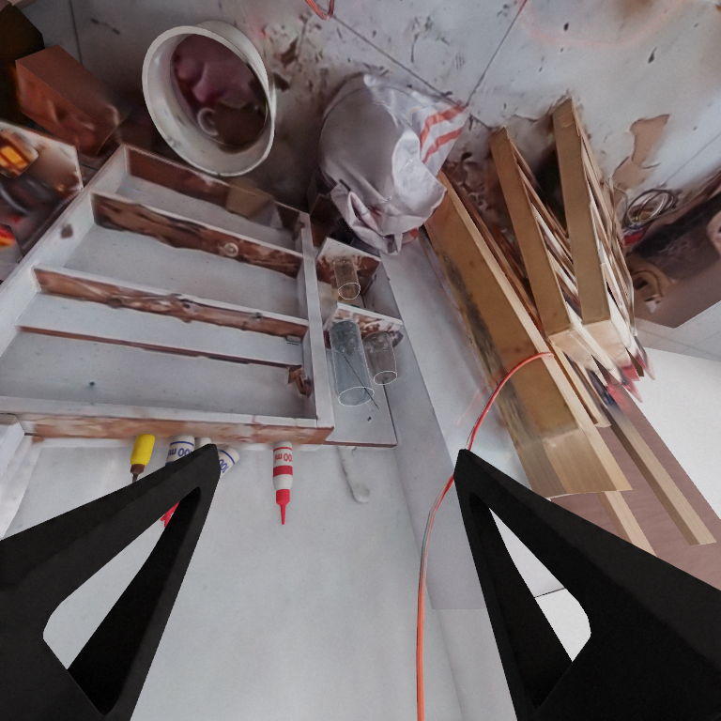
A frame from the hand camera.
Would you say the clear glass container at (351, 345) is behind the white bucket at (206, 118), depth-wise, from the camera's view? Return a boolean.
false
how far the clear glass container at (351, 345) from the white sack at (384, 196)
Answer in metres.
Just about 0.541 m.
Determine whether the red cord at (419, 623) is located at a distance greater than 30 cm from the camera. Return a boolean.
true
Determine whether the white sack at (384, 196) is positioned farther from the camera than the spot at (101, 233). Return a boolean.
true
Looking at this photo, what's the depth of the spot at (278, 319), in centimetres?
It's 73.2 cm away.
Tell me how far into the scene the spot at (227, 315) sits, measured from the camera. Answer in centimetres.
The camera is 69.7 cm from the spot at (227, 315).
